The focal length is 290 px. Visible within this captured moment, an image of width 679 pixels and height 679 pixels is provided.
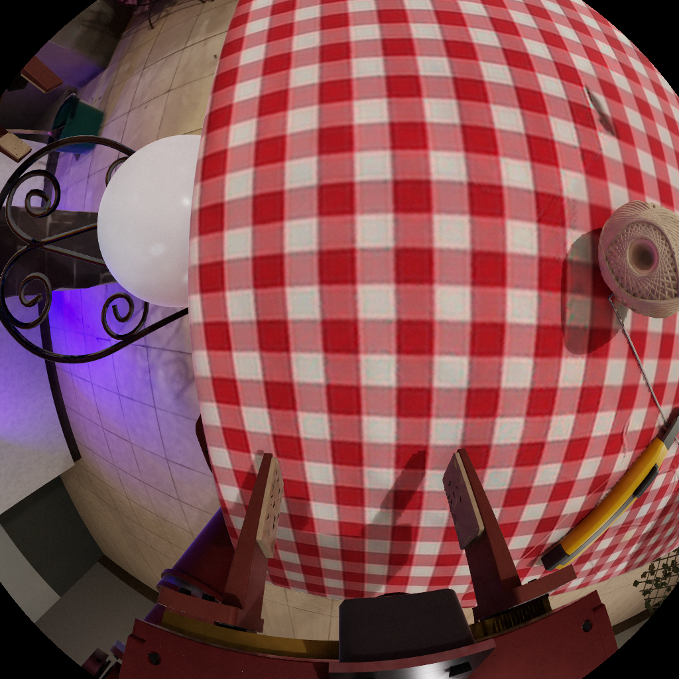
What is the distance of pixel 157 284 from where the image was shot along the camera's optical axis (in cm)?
22.2

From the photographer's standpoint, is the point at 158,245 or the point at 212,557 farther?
the point at 212,557

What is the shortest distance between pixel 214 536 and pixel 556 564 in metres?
0.48

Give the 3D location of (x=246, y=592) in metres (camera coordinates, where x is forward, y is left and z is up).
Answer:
(0.061, 0.028, -0.078)

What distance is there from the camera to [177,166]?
184 millimetres

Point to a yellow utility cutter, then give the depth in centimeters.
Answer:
(572, 548), 12.2 centimeters

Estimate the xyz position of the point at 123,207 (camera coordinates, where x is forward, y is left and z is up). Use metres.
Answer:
(0.178, 0.183, 0.112)

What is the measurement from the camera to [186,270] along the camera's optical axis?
21.8 centimetres

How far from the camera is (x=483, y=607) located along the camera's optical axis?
0.203ft

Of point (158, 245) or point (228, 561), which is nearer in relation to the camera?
point (158, 245)

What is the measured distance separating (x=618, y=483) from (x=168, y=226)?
0.40 metres

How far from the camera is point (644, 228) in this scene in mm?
62

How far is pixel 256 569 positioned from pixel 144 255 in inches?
9.30

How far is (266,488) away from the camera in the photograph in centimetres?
9.8

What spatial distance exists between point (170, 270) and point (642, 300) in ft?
1.01

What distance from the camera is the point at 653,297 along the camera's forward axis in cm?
6.6

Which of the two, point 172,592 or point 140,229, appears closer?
point 172,592

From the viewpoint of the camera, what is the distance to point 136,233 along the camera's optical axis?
18.5 cm
